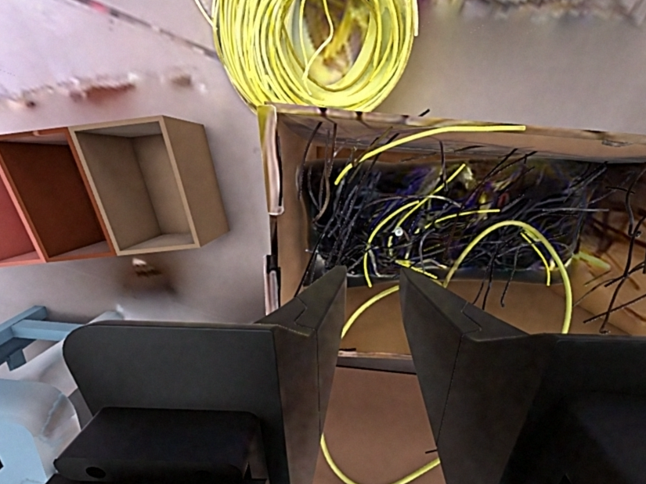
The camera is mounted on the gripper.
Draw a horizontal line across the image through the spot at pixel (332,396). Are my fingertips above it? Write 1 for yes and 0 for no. 1.
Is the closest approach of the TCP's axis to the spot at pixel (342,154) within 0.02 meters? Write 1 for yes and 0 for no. 0
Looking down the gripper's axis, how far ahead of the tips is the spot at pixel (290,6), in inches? About 13.9 inches.
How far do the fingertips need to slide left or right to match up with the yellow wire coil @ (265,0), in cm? Around 11.0 centimeters to the left.
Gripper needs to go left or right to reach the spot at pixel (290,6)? Should be left.
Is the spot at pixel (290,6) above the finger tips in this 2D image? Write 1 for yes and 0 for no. 1.
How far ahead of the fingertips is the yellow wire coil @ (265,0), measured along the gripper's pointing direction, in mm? Around 302 millimeters forward.
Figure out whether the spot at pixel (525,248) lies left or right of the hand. It's right for the spot at pixel (525,248).
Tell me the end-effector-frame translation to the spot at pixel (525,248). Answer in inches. The gripper should go 8.2 inches to the right, 3.3 inches down and 9.3 inches forward.
